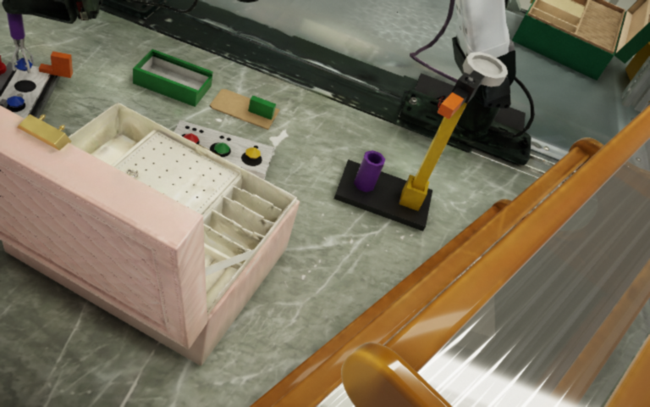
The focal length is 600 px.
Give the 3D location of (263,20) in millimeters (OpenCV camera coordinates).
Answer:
(-100, -298, 975)

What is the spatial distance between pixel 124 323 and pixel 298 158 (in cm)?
31.5

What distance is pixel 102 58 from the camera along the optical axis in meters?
0.821

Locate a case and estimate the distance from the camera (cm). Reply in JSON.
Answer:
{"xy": [145, 73], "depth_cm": 78.2}

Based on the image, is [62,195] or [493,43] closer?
[62,195]

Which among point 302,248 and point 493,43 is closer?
point 302,248

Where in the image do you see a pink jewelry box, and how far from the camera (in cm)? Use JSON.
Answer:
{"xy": [49, 202], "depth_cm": 38.5}

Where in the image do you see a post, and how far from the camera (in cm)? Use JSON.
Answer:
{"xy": [446, 131], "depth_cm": 66.6}

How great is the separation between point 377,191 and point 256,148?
0.161 m

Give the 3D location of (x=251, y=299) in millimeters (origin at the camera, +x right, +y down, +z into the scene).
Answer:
(-76, 99, 617)

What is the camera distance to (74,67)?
796 mm

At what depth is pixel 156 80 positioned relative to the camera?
78.5cm

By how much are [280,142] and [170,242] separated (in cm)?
45.9

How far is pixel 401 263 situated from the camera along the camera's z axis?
2.291 ft

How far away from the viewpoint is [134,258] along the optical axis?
38.7cm

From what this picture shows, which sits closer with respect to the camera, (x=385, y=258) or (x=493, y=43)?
(x=385, y=258)

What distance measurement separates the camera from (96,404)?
51.0cm

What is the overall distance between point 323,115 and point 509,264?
1.854 ft

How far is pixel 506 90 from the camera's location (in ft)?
2.608

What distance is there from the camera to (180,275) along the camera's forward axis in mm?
372
